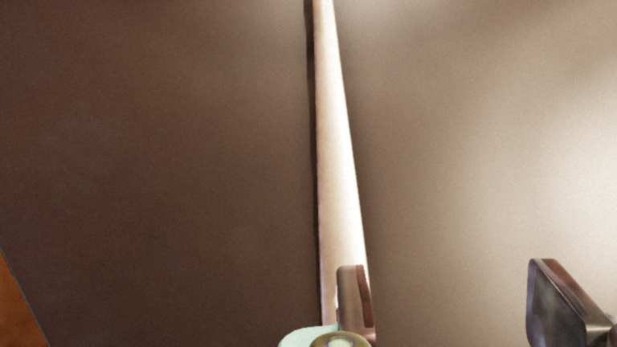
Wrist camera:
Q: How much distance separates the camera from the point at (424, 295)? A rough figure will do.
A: 25 cm
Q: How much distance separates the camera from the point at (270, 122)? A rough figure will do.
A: 28 cm
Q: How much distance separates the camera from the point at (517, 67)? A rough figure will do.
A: 29 cm
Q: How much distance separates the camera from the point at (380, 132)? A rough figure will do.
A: 28 cm
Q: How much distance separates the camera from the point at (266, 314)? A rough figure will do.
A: 25 cm
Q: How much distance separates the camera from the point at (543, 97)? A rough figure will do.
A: 28 cm
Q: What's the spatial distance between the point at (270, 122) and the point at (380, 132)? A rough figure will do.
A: 4 cm
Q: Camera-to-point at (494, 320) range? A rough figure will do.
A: 25 cm
